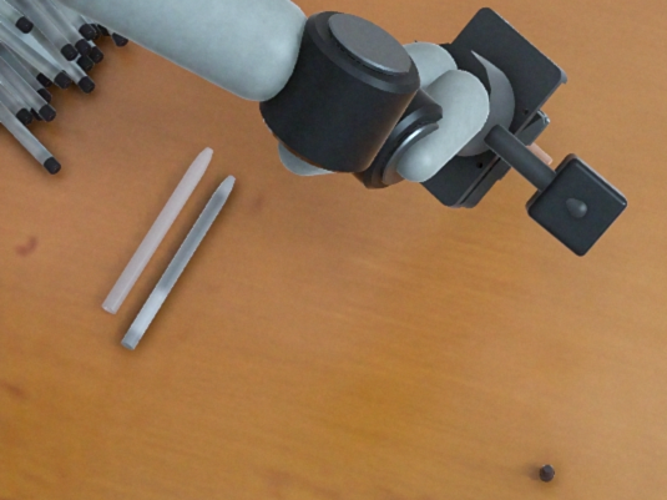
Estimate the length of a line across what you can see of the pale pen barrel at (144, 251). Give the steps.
True span ≈ 12.7 cm
Edges: (107, 311), (210, 148)
Apparent span = √((210 - 107)² + (311 - 148)²) = 193 px
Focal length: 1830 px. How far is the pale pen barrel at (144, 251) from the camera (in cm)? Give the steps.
Depth = focal length × true span / apparent span = 1830 × 12.7 / 193 = 120.4 cm
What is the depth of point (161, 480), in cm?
108.8
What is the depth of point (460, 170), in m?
1.051
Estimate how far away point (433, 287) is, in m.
1.139
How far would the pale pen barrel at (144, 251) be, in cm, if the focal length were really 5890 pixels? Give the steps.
Depth = focal length × true span / apparent span = 5890 × 12.7 / 193 = 387.6 cm
